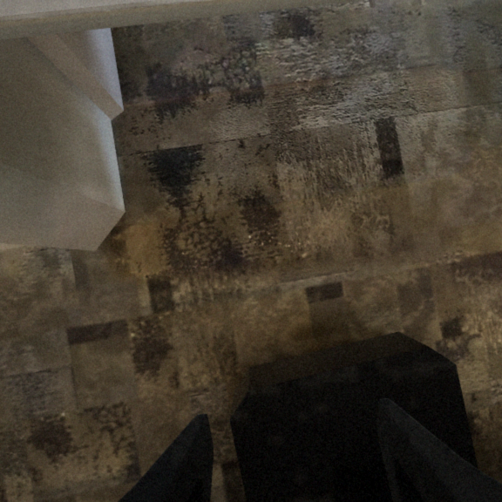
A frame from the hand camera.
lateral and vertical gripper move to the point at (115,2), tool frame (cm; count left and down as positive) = [+7.3, -12.7]
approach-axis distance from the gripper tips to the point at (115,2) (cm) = 11.4
